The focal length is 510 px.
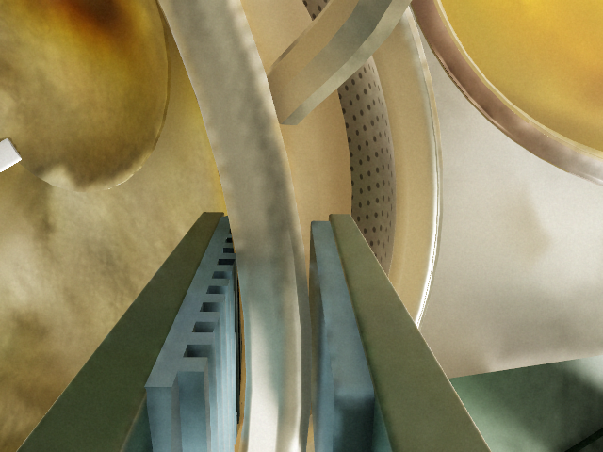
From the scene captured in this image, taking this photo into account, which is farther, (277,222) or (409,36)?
(409,36)

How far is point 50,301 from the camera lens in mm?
159

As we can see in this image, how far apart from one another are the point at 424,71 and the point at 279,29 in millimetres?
38

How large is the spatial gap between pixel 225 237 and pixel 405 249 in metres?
0.06

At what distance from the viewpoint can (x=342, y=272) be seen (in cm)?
6.0

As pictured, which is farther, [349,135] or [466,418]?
[349,135]

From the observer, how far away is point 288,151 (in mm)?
77

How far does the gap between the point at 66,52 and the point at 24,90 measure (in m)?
0.02

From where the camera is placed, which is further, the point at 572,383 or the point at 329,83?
the point at 572,383

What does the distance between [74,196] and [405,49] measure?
9.9cm

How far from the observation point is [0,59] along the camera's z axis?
13.4 cm

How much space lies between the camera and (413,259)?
4.79 inches

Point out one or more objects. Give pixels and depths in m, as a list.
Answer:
- large round metal container [438,239]: 0.120 m
- round metal pot [454,72]: 0.144 m

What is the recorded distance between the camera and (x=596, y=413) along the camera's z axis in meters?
0.73

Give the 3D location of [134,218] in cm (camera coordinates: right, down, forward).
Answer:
(-4.6, -0.2, 14.1)

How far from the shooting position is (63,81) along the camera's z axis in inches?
5.30

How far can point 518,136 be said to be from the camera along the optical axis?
143 mm

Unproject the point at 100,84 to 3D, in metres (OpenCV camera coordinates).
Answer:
(-0.051, -0.036, 0.130)
